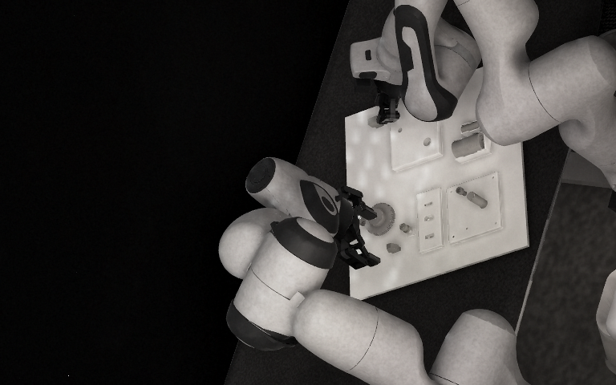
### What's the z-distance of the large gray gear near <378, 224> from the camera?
4.50 metres

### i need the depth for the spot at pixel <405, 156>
4.52 metres

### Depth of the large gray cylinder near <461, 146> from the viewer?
4.42 metres

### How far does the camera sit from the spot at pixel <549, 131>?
4.37 metres

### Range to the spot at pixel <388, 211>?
4.51 metres

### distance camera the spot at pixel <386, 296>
4.46 metres

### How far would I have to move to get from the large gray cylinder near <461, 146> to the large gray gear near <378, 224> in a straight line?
0.22 metres

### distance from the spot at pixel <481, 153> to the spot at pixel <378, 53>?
0.26 metres

